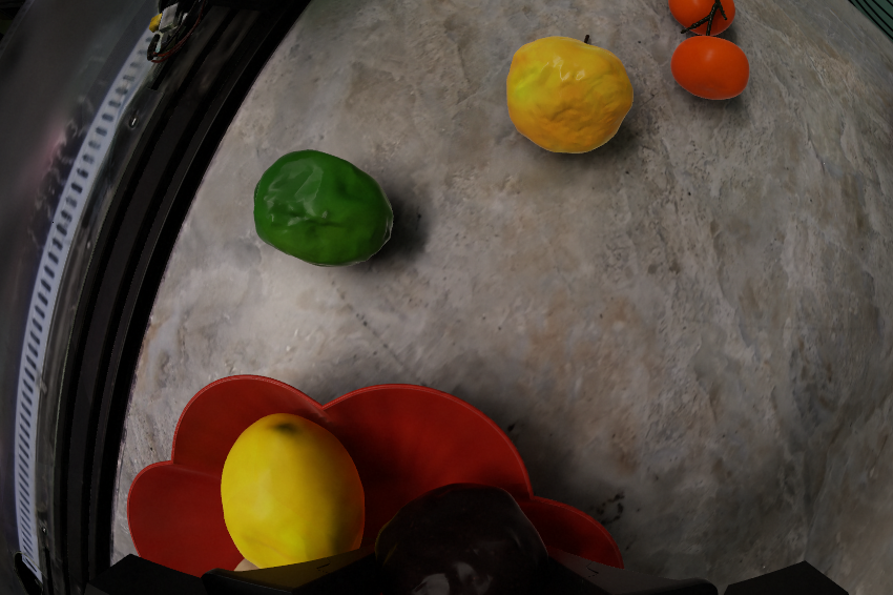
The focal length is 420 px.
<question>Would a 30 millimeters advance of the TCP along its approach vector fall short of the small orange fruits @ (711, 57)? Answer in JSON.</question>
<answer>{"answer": false}</answer>
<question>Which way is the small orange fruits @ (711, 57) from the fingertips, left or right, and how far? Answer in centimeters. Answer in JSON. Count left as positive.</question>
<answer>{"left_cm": -12}</answer>
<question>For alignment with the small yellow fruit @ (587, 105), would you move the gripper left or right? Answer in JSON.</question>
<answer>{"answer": "right"}</answer>
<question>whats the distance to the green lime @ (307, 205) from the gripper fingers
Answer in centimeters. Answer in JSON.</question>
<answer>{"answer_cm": 15}</answer>
